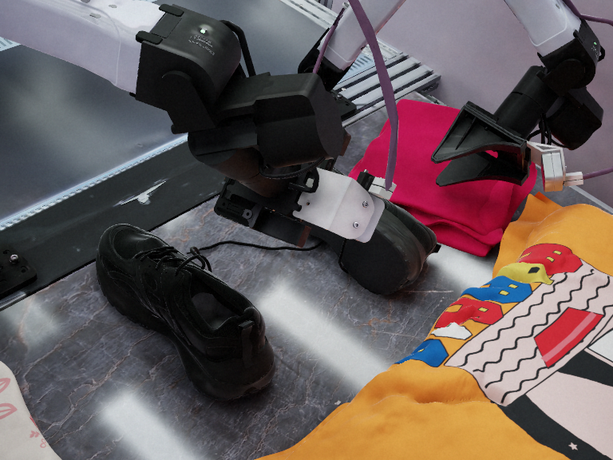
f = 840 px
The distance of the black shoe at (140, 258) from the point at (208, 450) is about twenty-three centimetres.
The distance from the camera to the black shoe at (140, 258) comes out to ninety-eight centimetres.
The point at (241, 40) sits seventy-one centimetres from the camera.
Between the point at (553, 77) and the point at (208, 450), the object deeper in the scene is the point at (553, 77).
